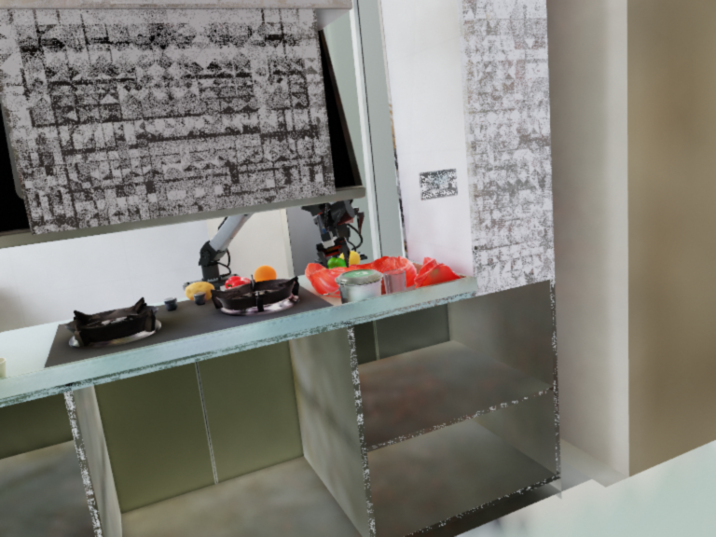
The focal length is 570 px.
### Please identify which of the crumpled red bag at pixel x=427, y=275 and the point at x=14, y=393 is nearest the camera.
The point at x=14, y=393 is nearer.

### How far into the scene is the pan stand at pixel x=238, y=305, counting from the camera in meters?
The pan stand at pixel x=238, y=305 sits about 1.63 meters away.

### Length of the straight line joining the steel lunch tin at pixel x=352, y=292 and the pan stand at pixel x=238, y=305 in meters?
Roughly 0.33 meters.

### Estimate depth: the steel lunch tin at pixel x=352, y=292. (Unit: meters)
The steel lunch tin at pixel x=352, y=292 sits about 1.58 meters away.

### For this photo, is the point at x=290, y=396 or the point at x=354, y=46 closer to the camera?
The point at x=290, y=396 is closest.

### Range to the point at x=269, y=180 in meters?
1.39 meters, roughly.

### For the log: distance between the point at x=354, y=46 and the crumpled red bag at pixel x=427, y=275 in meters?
Around 1.80 meters.

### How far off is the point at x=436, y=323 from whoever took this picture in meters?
Looks like 2.39 meters.

